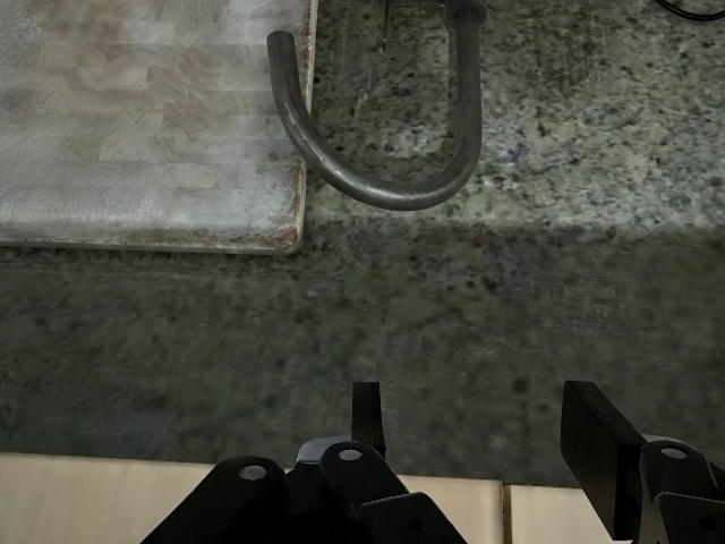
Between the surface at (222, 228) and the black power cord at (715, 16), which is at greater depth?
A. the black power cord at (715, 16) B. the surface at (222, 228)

A

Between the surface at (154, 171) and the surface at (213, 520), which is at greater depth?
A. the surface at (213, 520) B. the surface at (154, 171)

B

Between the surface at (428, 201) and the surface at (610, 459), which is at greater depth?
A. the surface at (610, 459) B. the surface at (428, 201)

B

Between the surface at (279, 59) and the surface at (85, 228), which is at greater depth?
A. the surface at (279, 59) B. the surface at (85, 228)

B

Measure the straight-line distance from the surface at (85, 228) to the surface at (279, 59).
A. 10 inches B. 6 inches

A

